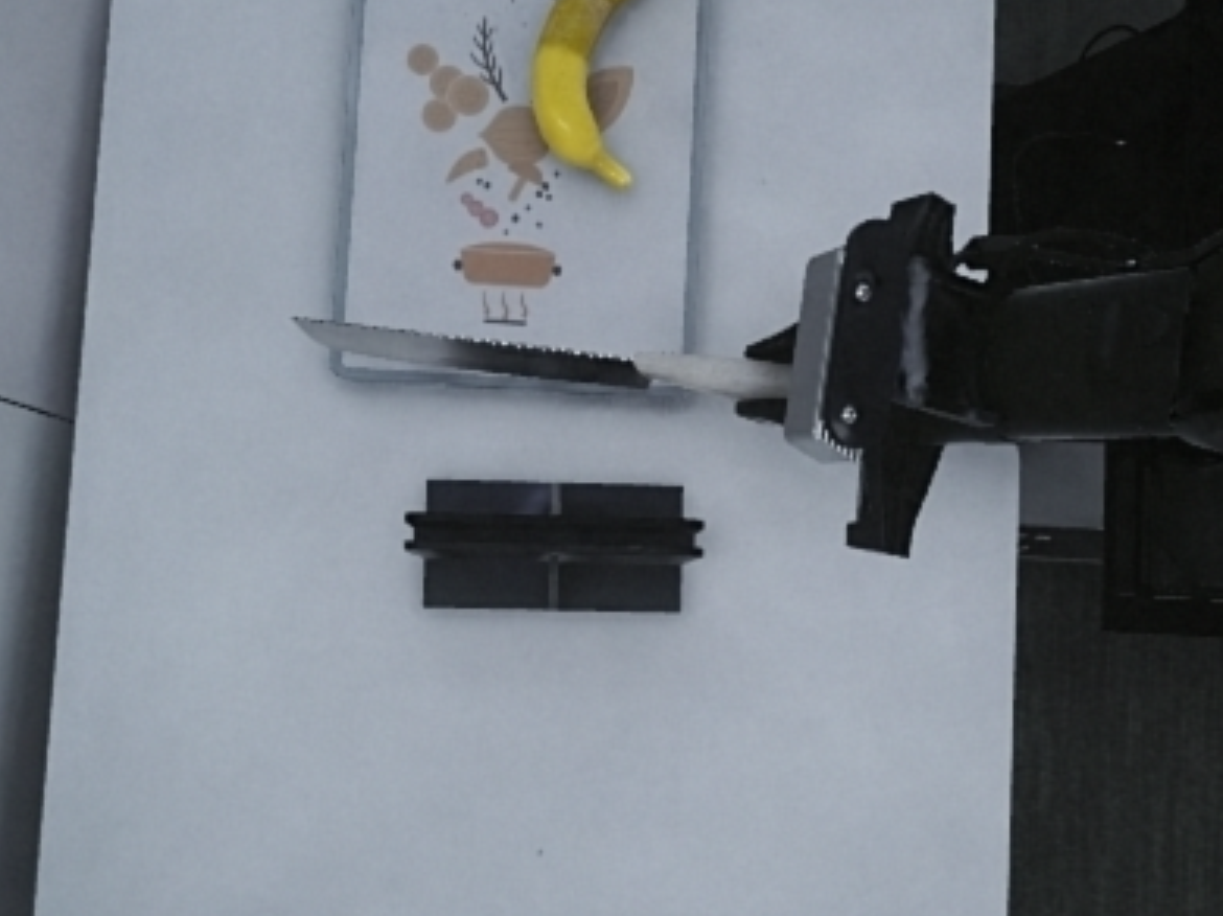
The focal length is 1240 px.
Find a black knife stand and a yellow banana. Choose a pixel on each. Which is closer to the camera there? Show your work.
Black knife stand: at (578, 522), depth ≈ 64.6 cm
Yellow banana: at (569, 70), depth ≈ 74.5 cm
Depths: 64.6 < 74.5
Answer: black knife stand
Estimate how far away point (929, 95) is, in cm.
79.8
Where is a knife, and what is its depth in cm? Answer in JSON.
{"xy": [763, 381], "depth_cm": 55.1}
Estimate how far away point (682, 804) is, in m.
0.76
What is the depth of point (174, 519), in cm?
76.2
